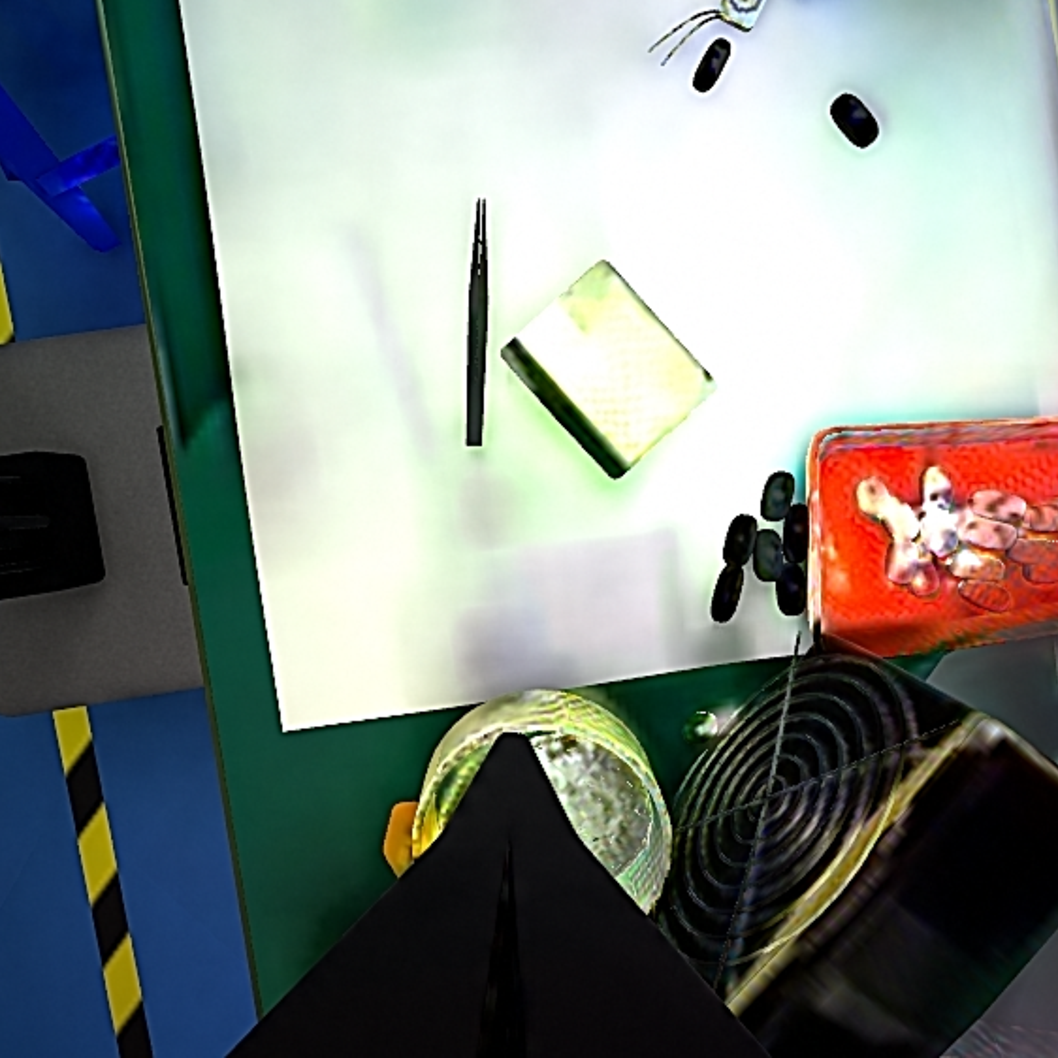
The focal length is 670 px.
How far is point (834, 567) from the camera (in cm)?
26.5
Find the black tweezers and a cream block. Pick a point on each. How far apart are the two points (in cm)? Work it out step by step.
Black tweezers: pixel (475, 311), depth ≈ 25.2 cm
Cream block: pixel (629, 386), depth ≈ 24.4 cm
Offset in the image plane ≈ 6.4 cm
Depth offset = 25.2 - 24.4 = 0.8 cm
Distance = √(offset in the image plane² + depth offset²) = √(6.4² + 0.8²) = 6.4 cm
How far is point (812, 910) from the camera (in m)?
0.175
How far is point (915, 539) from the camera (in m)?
0.265
